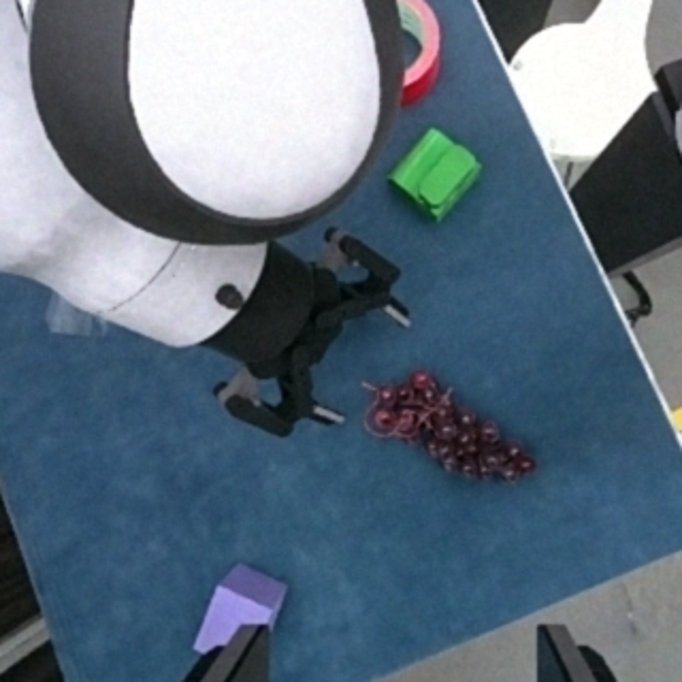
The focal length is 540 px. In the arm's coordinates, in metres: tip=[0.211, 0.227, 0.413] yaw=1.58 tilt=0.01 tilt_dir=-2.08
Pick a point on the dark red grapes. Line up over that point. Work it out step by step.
Dark red grapes: pixel (444, 450)
Where the gripper would land: (419, 448)
Gap right in the image ≈ 0.022 m
Gap up in the image ≈ 0.003 m
Image right, in the arm's axes = (cos(yaw), sin(yaw)) = (cos(1.58), sin(1.58)) = (-0.009, 1.000)
Image up, in the arm's axes = (-sin(yaw), cos(yaw)) = (-1.000, -0.009)
Move = gap right × image right + gap up × image up = 0.022 × (-0.009, 1.000) + 0.003 × (-1.000, -0.009) = (-0.003, 0.022) m
New position = tip + move = (0.211, 0.227) + (-0.003, 0.022) = (0.208, 0.249) m
Length of the move = √((-0.003)² + 0.022²) = 0.022 m
Lined up already (within 0.02 m)? 0.022 ≥ 0.02, so no
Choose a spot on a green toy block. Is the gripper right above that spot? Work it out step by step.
Green toy block: pixel (442, 173)
Where the gripper would land: (419, 448)
Gap right in the image ≈ 0.021 m
Gap up in the image ≈ 0.246 m
Image right, in the arm's axes = (cos(yaw), sin(yaw)) = (cos(1.58), sin(1.58)) = (-0.009, 1.000)
Image up, in the arm's axes = (-sin(yaw), cos(yaw)) = (-1.000, -0.009)
Move = gap right × image right + gap up × image up = 0.021 × (-0.009, 1.000) + 0.246 × (-1.000, -0.009) = (-0.246, 0.019) m
New position = tip + move = (0.211, 0.227) + (-0.246, 0.019) = (-0.035, 0.246) m
Length of the move = √((-0.246)² + 0.019²) = 0.247 m
Lined up (within 0.02 m)? 0.247 ≥ 0.02, so no
